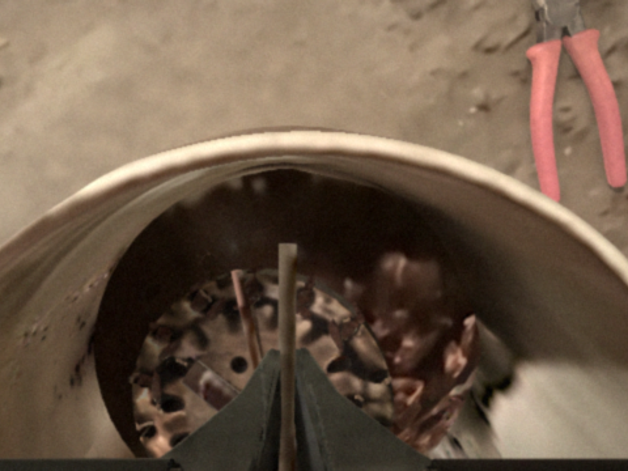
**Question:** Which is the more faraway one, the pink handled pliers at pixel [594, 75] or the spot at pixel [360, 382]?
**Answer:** the pink handled pliers at pixel [594, 75]

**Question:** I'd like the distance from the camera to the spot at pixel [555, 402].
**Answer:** roughly 0.234 m

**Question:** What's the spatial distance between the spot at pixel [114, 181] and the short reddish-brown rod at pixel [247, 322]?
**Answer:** roughly 0.108 m

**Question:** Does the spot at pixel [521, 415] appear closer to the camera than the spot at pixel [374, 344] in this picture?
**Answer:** no

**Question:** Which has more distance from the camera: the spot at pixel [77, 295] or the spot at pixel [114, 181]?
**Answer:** the spot at pixel [77, 295]

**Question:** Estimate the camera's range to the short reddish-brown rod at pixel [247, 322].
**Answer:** roughly 0.219 m

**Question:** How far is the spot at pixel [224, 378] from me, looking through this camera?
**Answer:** roughly 0.230 m

